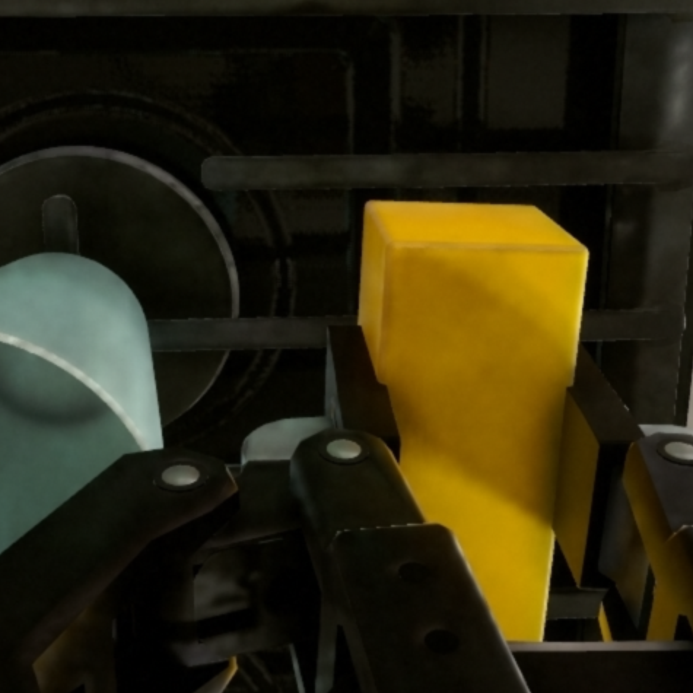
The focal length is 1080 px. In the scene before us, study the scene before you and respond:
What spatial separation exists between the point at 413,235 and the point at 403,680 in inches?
2.84

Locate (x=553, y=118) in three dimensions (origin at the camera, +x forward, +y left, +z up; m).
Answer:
(0.360, -0.069, 0.076)

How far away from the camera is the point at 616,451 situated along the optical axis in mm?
135

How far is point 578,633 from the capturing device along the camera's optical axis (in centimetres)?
39.6

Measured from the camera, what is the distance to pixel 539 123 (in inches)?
14.18

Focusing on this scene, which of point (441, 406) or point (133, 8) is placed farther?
point (133, 8)

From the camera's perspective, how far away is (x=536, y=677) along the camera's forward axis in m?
0.095

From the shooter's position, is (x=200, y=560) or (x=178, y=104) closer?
(x=200, y=560)

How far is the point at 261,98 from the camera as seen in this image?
1.244 ft

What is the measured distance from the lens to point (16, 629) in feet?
0.306

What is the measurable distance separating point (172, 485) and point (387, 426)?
0.102ft

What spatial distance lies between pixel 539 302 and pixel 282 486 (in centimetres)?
4.3

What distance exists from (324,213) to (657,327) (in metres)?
0.124

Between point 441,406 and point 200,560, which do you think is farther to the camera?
point 441,406

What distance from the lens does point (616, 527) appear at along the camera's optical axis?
0.137 m

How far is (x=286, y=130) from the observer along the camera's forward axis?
15.09 inches

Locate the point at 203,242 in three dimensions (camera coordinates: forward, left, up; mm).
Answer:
(365, 48, 35)

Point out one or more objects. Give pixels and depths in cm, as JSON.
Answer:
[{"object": "stove grate", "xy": [654, 137], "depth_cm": 33.4}]
